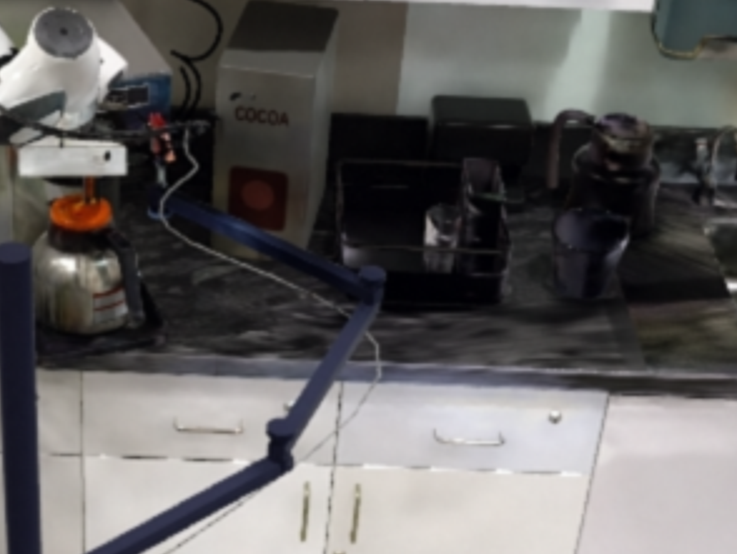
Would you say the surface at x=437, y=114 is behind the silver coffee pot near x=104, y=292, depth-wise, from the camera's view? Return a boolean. true
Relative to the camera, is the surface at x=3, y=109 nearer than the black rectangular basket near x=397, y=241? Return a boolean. true
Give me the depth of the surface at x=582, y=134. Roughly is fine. 10 feet
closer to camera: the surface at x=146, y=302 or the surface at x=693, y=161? the surface at x=146, y=302
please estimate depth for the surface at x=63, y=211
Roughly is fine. 8 feet
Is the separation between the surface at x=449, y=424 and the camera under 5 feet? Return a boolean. false
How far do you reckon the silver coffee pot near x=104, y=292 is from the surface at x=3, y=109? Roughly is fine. 2 feet
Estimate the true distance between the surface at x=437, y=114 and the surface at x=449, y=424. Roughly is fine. 2 feet
